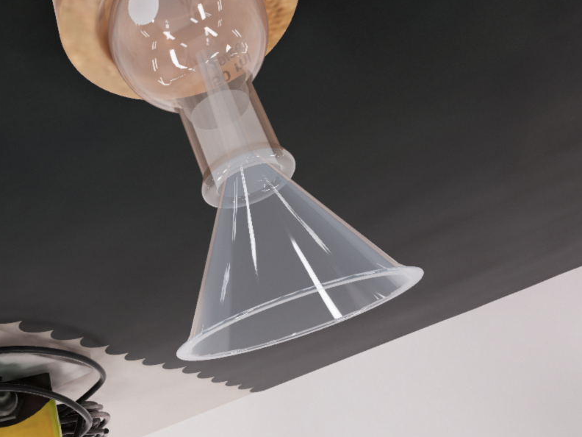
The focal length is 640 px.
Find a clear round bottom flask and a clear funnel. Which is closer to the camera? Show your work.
Clear round bottom flask: pixel (203, 68), depth ≈ 18.1 cm
Clear funnel: pixel (271, 297), depth ≈ 13.6 cm
Comparison: 13.6 < 18.1
Closer to the camera: clear funnel
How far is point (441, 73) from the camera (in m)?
0.324
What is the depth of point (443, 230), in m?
0.515
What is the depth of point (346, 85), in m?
0.312
